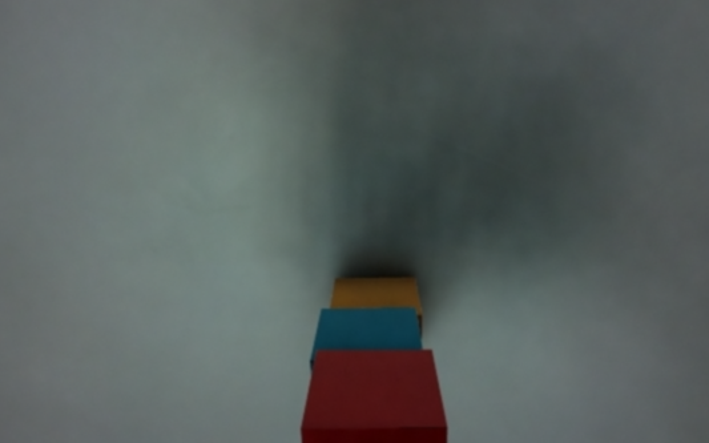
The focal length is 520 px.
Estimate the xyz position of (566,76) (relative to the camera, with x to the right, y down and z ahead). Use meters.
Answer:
(0.093, -0.064, 0.225)

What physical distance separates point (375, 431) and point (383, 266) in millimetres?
120

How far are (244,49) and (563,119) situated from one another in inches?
5.71

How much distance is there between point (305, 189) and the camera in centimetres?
24.5

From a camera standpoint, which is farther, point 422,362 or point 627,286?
point 627,286

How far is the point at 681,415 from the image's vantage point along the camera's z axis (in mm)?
274

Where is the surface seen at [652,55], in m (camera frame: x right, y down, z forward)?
(0.129, -0.072, 0.221)

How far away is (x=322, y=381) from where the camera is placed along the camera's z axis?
0.16 metres

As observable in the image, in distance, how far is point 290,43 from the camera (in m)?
0.23

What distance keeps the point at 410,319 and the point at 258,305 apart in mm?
91

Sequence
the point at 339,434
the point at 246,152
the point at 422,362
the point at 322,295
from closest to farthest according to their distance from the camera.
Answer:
the point at 339,434 < the point at 422,362 < the point at 246,152 < the point at 322,295

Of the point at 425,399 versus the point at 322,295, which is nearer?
the point at 425,399

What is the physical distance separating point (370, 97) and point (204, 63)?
7.5 centimetres

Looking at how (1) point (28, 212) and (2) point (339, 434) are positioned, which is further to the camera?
(1) point (28, 212)

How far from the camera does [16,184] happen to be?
9.81 inches

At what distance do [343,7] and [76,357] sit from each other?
22.3 cm

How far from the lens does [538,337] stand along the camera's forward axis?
0.26m

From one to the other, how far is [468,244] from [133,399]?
19.8cm

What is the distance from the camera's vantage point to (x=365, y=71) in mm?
228

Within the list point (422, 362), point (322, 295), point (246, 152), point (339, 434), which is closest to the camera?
point (339, 434)

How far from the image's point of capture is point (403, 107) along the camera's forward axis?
232mm

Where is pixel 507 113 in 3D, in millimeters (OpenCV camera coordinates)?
(69, -48, 231)

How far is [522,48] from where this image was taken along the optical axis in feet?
0.73
